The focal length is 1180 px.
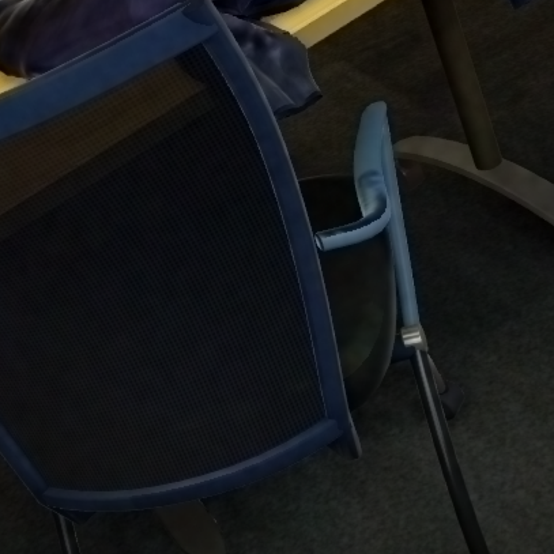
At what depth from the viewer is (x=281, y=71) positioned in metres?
1.270

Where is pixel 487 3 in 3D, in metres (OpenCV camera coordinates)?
(0.518, -0.672, 2.866)

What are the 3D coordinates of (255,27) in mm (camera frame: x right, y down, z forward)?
(-24, -275, 1294)

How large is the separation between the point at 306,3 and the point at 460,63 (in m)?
0.598

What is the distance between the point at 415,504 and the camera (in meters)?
1.697

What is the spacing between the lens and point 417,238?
2.204 m

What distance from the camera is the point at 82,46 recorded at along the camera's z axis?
1411mm

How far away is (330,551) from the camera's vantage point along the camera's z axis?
1687 mm

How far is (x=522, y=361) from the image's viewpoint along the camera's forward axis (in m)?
1.845

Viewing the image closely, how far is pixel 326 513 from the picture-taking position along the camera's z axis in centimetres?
174.7

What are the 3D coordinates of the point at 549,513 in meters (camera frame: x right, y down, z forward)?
(0.369, 0.320, 1.597)

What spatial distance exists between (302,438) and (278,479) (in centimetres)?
65.9

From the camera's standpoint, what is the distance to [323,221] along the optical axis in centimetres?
144.6

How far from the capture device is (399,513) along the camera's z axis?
5.560ft
